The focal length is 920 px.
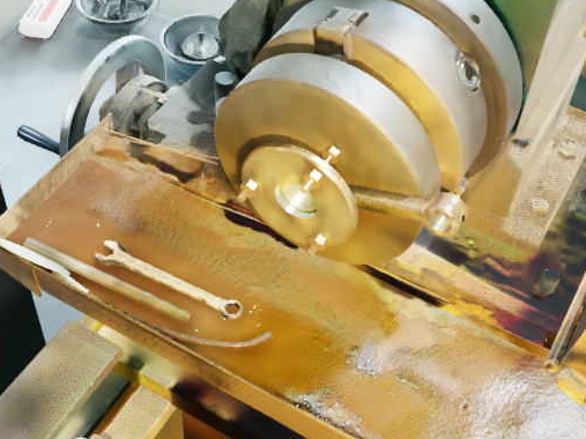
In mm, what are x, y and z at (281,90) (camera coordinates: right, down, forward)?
(-7, -74, 529)

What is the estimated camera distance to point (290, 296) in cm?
72.1

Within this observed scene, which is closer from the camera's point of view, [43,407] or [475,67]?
[475,67]

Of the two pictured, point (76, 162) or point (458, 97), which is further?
point (76, 162)

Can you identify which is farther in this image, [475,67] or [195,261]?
[195,261]

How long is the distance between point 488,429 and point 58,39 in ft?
5.612

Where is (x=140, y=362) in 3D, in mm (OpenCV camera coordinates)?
(-119, 111, 717)

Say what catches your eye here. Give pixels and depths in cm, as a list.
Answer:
- metal bowl (103, 0): 210.9 cm
- combination wrench (220, 303): 70.6 cm
- straight metal rod (118, 288): 70.6 cm
- lathe chuck (383, 96): 52.0 cm

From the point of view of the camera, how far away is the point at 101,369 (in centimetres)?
68.4

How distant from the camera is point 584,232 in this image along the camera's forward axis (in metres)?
0.787

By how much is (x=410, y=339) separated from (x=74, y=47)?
62.86 inches

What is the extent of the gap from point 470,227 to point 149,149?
0.289m

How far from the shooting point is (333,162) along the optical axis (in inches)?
21.27

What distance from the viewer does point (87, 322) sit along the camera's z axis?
2.374ft

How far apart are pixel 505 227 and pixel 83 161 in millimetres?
364

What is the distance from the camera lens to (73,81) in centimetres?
202.5

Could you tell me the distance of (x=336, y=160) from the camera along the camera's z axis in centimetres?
53.8

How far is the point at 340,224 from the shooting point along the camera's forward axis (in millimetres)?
549
